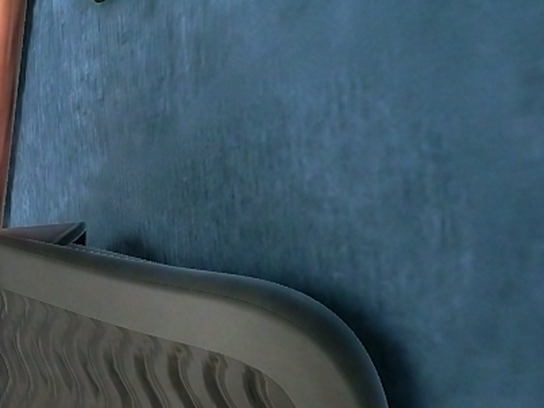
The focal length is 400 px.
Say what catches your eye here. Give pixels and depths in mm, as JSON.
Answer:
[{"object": "stick", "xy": [10, 7], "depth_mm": 246}]

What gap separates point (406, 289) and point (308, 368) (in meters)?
0.033

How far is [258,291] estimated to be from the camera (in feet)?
0.312

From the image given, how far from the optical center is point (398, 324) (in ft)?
0.336

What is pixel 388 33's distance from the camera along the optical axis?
10.6cm

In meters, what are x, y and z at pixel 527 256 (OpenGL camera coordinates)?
(0.050, -0.011, -0.088)

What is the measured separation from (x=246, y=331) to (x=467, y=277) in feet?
0.165

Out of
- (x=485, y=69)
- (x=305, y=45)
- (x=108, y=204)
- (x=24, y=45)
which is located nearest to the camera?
(x=485, y=69)

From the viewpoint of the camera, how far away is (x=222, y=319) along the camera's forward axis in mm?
91

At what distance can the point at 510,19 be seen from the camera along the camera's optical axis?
0.091 m

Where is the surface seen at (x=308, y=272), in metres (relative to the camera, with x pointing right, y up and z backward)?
(0.010, -0.020, -0.118)

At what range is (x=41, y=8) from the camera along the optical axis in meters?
0.246

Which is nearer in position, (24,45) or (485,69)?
(485,69)

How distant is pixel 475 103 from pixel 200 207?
92 millimetres

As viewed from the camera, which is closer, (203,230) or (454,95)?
(454,95)

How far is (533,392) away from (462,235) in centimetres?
3.3

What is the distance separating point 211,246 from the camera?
144mm

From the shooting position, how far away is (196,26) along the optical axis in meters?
0.152
